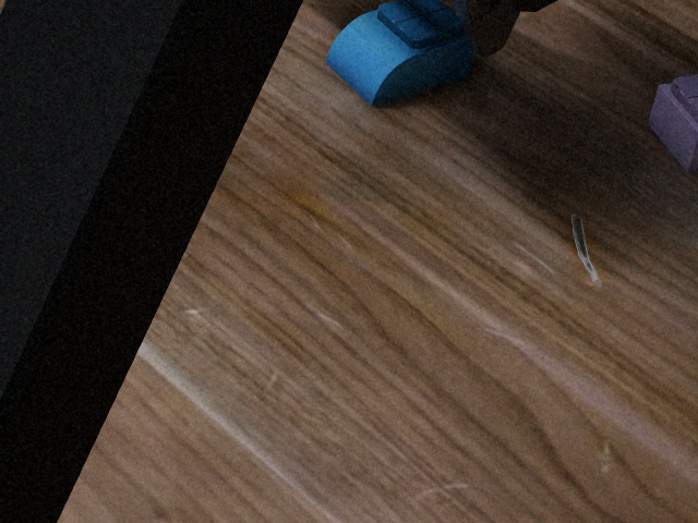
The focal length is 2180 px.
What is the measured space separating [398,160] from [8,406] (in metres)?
0.43

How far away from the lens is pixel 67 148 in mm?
388

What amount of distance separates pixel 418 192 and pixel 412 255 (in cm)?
3.7

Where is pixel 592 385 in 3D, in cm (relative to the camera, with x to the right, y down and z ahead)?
(8.2, 4.2, 73.4)

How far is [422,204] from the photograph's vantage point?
79.6 cm

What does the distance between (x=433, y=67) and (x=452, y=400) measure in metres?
0.17

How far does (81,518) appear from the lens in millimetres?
659

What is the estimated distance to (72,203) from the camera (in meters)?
0.39

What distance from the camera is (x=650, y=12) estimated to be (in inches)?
36.01

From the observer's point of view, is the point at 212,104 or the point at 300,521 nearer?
the point at 212,104

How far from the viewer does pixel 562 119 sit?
848 mm

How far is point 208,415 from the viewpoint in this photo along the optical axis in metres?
0.70

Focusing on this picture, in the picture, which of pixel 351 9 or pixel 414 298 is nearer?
pixel 414 298

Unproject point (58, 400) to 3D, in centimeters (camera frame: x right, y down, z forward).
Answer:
(-5.4, 2.6, 40.7)

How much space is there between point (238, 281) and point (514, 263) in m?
0.10

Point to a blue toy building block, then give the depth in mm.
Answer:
(401,63), 833 mm

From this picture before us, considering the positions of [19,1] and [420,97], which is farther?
[420,97]

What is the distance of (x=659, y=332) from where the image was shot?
0.76 meters
